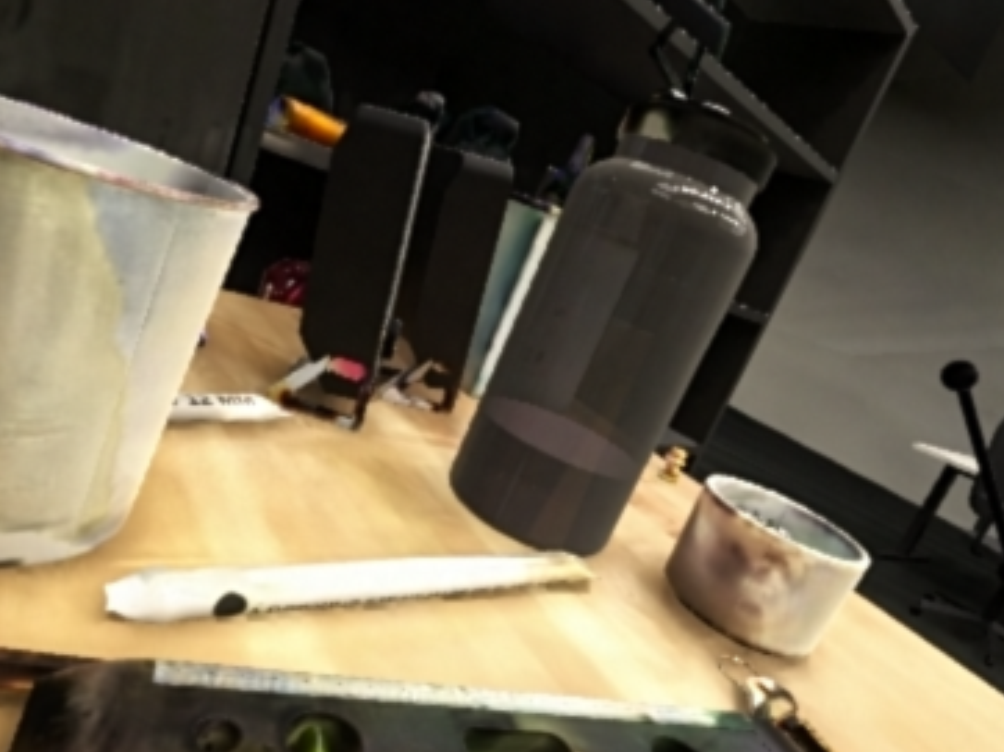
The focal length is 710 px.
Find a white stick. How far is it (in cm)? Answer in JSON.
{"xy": [142, 595], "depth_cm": 20.2}
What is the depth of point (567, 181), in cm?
125.9
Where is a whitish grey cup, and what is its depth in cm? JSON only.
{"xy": [101, 245], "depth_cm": 16.8}
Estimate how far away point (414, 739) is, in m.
0.17
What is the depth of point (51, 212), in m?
0.16
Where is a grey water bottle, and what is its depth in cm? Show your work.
Location: (556, 431)
Edge pixels: (506, 534), (697, 152)
Apparent span = √((697 − 506)² + (534 − 152)²) = 427 px
Actual span ≈ 18.9 cm
Distance = focal length × actual span ÷ apparent span = 710 × 18.9 ÷ 427 = 31.4 cm
